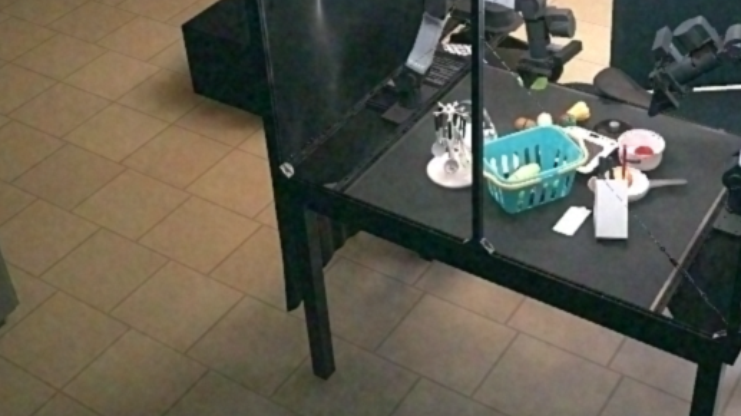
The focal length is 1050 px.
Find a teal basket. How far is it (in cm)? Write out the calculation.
Pixel: (552, 141)
Opposite edges: (487, 181), (585, 149)
Size in pixels = sqrt((585 - 487)**2 + (181 - 149)**2) = 103 px
Real size ~ 25.3 cm
Distance from the camera = focal length * real size / size in pixels = 1050 * 25.3 / 103 = 257.9 cm
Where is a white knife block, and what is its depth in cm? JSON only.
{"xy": [611, 227], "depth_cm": 246.1}
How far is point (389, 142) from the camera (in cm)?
284.0
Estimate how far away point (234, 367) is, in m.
3.257
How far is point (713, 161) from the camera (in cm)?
270.5
